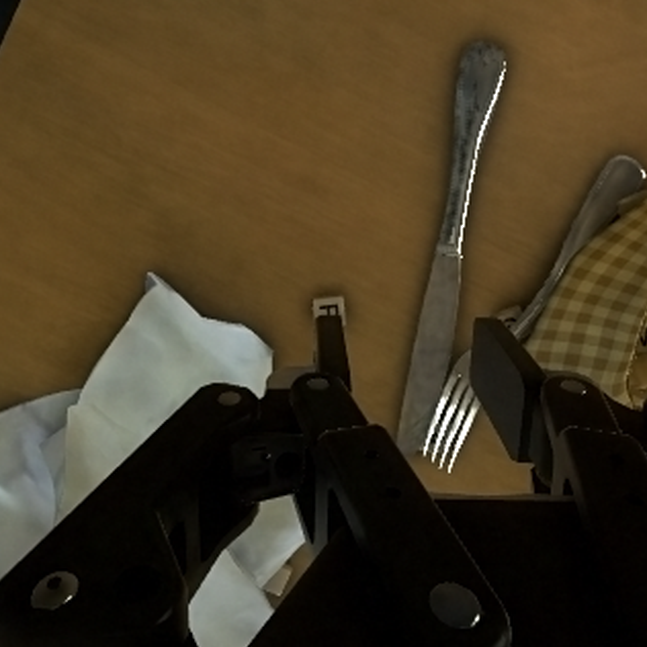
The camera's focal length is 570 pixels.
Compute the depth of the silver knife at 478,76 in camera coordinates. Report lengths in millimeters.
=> 304
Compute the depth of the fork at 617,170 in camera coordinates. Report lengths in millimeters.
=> 327
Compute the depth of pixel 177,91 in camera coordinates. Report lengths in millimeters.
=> 306
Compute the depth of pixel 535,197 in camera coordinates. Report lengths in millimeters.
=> 334
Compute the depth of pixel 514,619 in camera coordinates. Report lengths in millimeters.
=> 79
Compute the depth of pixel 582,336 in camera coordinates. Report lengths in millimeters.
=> 319
